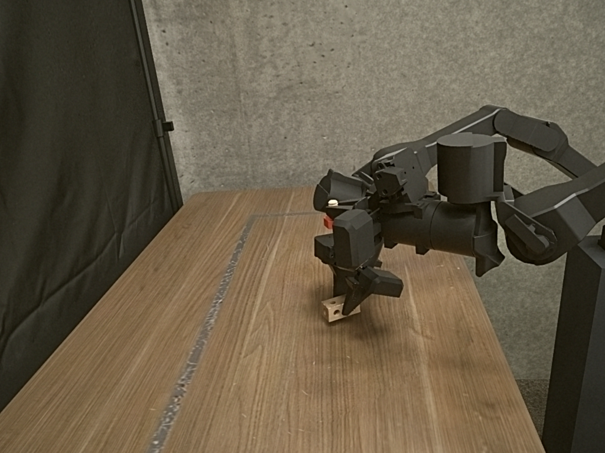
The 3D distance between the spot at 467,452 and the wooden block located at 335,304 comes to 310 millimetres.
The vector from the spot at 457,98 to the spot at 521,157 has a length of 257 millimetres.
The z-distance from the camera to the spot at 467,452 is 574 millimetres.
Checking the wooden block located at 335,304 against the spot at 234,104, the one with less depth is the wooden block located at 335,304.
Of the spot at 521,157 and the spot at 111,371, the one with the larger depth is the spot at 521,157.
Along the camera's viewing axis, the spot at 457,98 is 1365 millimetres out.
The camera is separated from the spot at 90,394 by 724 millimetres.
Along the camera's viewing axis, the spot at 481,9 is 1270 millimetres out.
